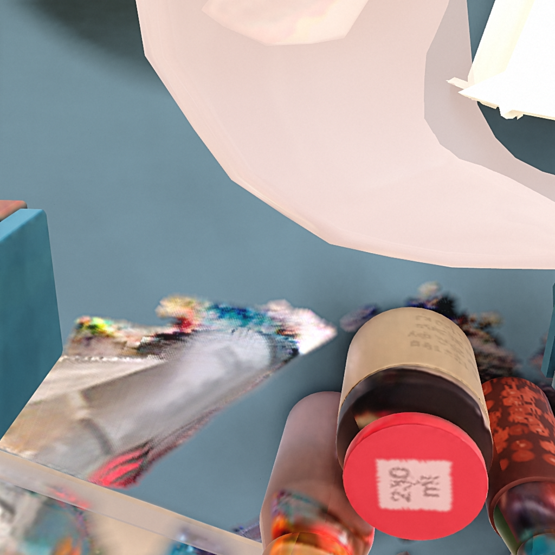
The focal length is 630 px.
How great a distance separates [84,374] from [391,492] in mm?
188

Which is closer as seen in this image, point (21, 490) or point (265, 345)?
point (265, 345)

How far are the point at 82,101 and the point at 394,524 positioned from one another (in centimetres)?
22.3

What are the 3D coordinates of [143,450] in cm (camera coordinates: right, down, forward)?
(-7.5, 9.7, 35.1)

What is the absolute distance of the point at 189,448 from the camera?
0.345 metres

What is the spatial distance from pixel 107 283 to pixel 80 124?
0.079 metres

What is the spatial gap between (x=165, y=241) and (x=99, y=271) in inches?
1.59

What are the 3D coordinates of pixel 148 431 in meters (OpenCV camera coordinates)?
(-0.071, 0.085, 0.346)

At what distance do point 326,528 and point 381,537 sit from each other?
12.4 centimetres

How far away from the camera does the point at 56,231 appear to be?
12.27 inches

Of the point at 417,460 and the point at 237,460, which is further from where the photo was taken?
the point at 237,460

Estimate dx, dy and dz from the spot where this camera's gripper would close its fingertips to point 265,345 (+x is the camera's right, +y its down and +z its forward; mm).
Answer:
(-9, 32, 229)

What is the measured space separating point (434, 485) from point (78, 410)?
21.1cm

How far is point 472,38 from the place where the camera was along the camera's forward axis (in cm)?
24.8

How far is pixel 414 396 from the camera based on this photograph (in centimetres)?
22.5

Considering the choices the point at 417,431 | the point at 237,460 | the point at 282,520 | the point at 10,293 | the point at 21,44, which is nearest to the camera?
the point at 10,293

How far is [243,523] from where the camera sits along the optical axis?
358 mm

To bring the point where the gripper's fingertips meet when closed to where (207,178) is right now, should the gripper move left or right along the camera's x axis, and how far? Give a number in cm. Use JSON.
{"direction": "left", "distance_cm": 3.5}

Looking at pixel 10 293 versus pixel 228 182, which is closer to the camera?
pixel 10 293

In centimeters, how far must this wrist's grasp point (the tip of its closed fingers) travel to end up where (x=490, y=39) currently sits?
16.3

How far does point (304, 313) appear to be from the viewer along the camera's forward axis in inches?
11.95

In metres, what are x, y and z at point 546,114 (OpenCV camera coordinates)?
(0.059, -0.036, 0.138)

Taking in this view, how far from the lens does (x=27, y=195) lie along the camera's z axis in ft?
1.009

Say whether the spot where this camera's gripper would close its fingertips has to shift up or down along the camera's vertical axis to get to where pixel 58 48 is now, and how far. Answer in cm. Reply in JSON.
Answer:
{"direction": "up", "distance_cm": 10.4}

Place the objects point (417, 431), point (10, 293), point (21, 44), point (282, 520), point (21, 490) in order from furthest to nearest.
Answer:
point (21, 490), point (21, 44), point (282, 520), point (417, 431), point (10, 293)

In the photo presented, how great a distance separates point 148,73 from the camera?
0.275 m

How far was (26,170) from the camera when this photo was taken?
0.303 m
